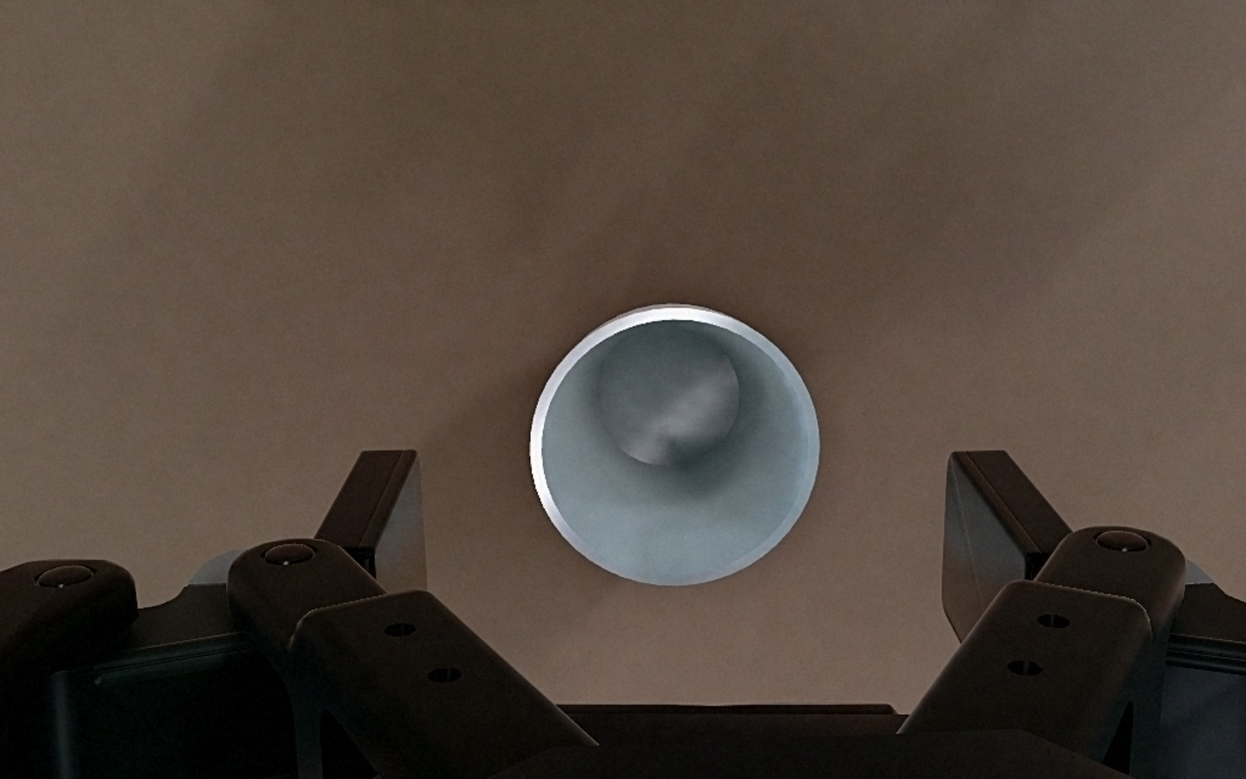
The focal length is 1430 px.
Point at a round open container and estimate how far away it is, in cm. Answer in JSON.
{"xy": [623, 455], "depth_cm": 26.0}
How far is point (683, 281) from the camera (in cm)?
25.8
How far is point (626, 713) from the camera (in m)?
0.112
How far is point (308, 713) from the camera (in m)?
0.115
